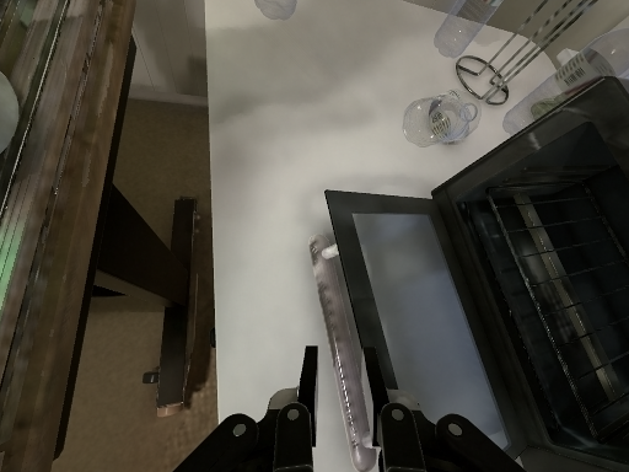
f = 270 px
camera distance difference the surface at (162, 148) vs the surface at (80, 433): 345 millimeters
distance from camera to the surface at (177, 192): 1046 millimeters
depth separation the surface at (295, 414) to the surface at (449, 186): 217 millimeters
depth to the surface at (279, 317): 263 millimeters
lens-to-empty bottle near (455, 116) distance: 316 millimeters
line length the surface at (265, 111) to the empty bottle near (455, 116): 237 millimeters
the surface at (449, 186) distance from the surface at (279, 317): 248 millimeters
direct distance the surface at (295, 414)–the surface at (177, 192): 1104 millimeters
